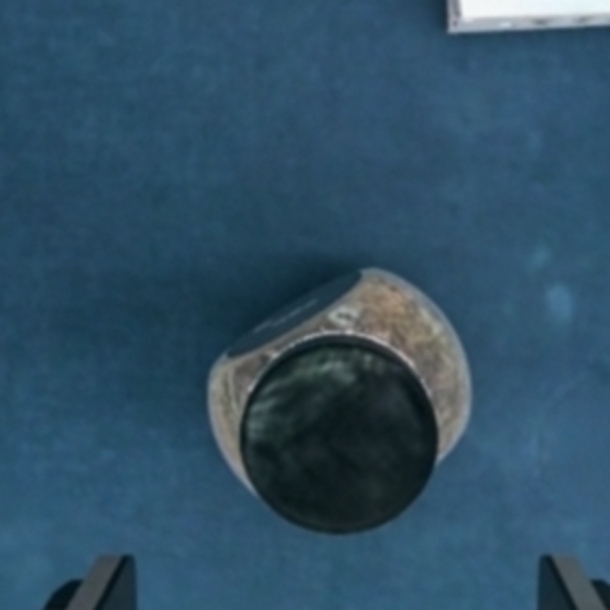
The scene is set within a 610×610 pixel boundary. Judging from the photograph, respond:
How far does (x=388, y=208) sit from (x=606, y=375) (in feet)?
0.384

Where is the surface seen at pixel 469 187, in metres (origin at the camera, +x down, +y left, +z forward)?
(-0.048, -0.068, 0.353)

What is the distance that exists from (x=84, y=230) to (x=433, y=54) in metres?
0.160

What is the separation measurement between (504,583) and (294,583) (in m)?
0.092

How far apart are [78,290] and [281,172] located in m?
0.099

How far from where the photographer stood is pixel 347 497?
0.279m

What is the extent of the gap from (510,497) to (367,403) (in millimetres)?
137

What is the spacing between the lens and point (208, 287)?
36.6 centimetres

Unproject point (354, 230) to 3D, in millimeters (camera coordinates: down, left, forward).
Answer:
(-31, -21, 359)

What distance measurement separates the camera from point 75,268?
0.367 meters

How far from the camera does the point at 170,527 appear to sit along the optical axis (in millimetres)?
387

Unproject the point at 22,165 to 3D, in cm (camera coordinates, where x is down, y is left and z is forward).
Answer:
(-5.7, 11.6, 36.0)

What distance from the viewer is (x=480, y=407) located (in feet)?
1.216

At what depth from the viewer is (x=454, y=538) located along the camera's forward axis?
382mm

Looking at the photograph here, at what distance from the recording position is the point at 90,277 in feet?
1.206

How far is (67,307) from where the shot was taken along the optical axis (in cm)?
37.1

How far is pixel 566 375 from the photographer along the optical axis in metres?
0.366
